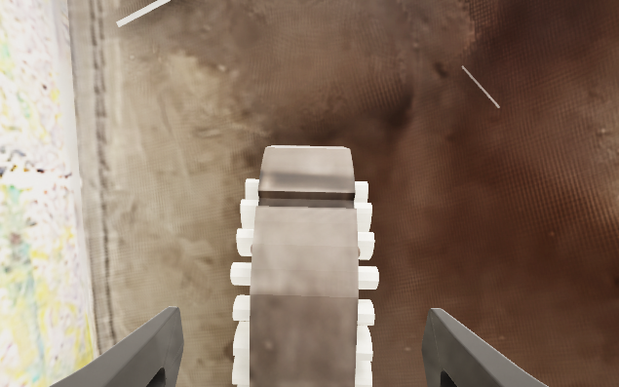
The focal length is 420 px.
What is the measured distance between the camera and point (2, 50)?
0.161 meters

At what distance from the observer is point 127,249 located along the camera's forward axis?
203mm

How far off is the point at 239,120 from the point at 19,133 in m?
0.091

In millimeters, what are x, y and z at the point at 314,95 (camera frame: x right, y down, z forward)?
(2, -45, 194)

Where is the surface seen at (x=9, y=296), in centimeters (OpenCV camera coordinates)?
(-11.3, 3.9, 15.4)

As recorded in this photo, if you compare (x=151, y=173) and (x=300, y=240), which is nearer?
(x=300, y=240)

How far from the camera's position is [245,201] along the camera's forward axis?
0.410ft

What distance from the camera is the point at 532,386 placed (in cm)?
7.1

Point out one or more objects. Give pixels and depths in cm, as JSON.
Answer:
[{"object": "toothed metallic ring", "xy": [284, 218], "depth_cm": 11.0}]

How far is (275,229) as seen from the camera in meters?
0.109

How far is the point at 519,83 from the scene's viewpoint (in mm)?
194

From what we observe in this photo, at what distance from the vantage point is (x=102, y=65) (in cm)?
19.2

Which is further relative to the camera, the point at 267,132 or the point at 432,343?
the point at 267,132

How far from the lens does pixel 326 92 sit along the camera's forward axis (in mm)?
194

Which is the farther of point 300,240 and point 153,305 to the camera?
point 153,305

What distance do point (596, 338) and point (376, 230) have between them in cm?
11.8

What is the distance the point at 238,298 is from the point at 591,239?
174mm

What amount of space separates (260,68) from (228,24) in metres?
0.024
